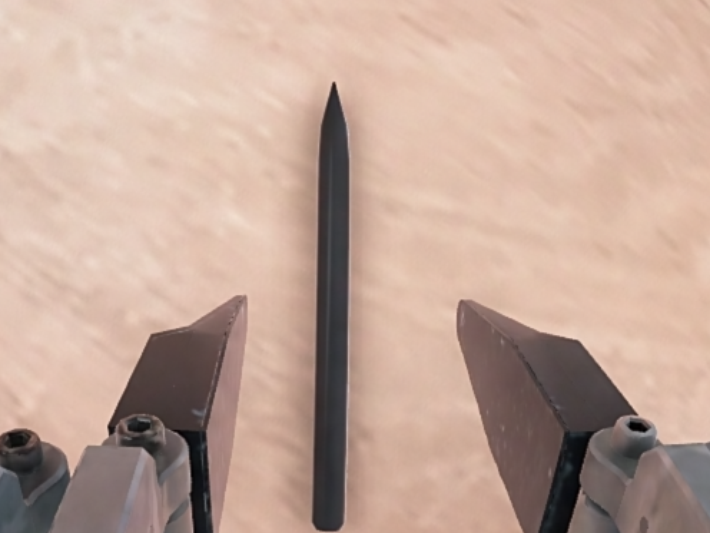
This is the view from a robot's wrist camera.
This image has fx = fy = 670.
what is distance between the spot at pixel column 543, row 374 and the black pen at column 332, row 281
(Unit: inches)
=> 3.6 inches
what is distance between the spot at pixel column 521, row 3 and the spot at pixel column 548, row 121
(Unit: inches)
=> 1.6 inches
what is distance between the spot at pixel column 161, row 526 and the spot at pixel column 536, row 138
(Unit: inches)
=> 6.6 inches
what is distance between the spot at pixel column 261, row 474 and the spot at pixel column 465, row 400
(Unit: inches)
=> 2.4 inches
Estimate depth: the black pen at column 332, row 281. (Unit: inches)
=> 7.0 inches
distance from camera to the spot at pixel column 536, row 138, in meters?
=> 0.198 meters
